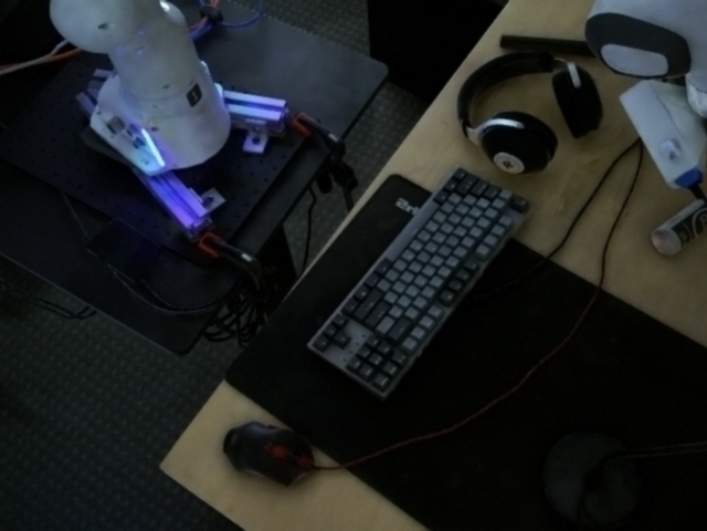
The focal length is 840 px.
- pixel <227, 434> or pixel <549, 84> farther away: pixel <549, 84>
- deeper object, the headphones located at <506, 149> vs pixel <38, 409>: pixel <38, 409>
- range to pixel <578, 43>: 134.8 centimetres
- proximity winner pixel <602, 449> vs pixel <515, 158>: pixel <602, 449>
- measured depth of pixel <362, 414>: 109.5 centimetres
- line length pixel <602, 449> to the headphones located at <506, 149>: 42.7 centimetres
